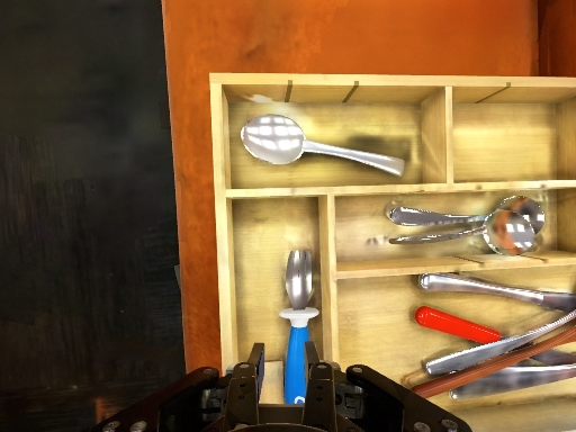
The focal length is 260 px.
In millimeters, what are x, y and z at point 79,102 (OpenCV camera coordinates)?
(-608, -329, 759)

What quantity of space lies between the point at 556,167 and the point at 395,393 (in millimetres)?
277

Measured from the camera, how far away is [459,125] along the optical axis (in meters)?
0.237

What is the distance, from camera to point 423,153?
232 millimetres

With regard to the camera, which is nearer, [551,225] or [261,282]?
[261,282]

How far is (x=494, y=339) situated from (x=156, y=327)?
82.9 centimetres

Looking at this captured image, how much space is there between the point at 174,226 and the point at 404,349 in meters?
0.704

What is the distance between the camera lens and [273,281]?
0.225 m

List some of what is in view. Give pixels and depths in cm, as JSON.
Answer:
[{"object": "teaspoon", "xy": [407, 216], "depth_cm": 22.9}, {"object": "silver utensil", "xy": [556, 299], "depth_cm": 24.6}, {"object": "silver spoon", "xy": [510, 234], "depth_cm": 23.7}, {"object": "brown spoon", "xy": [568, 336], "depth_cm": 23.1}, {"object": "red handled utensil", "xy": [438, 321], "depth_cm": 22.7}]

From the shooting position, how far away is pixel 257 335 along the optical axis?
22.4 cm

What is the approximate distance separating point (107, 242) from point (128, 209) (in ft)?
0.379

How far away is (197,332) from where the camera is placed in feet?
1.233

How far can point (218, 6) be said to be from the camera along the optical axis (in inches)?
13.53

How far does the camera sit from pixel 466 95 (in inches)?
8.65

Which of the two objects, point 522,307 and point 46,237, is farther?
point 46,237

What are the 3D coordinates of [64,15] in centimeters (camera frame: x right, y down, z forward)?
(-64.4, -57.9, 75.2)

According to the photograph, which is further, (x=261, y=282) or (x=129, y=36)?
(x=129, y=36)

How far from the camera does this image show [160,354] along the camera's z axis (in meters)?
0.785
